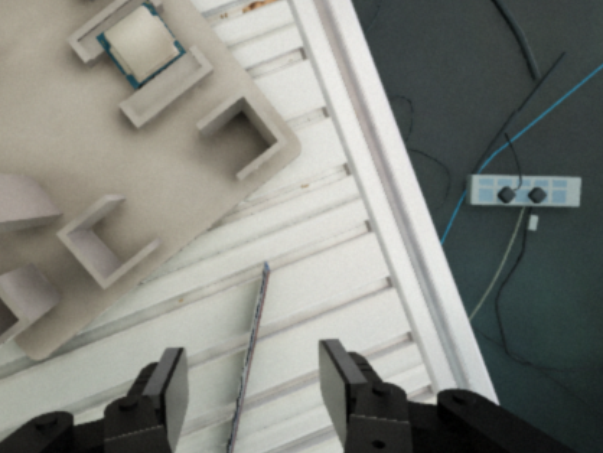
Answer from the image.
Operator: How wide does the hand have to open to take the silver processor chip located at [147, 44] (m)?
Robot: 0.037 meters
